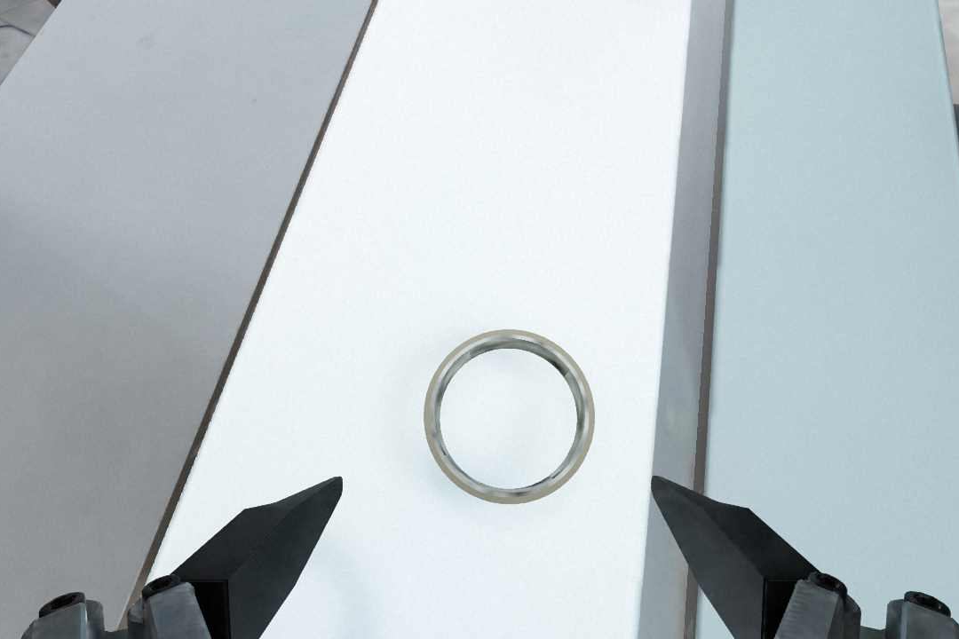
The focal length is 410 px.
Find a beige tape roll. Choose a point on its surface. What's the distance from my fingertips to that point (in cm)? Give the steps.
Where the fingertips would meet: at (497, 466), depth ≈ 15.2 cm
Beige tape roll: at (582, 414), depth ≈ 21.0 cm
Ahead = object depth - fingertip depth = 21.0 - 15.2 = 5.8 cm
Right of the fingertips ≈ 4.3 cm
Down from the fingertips ≈ -0.6 cm
Total distance = √(ahead² + right² + down²) = √(5.8² + 4.3² + (-0.6)²) = 7.2 cm
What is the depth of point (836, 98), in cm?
29.2
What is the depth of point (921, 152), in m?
0.278
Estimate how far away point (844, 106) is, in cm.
29.0
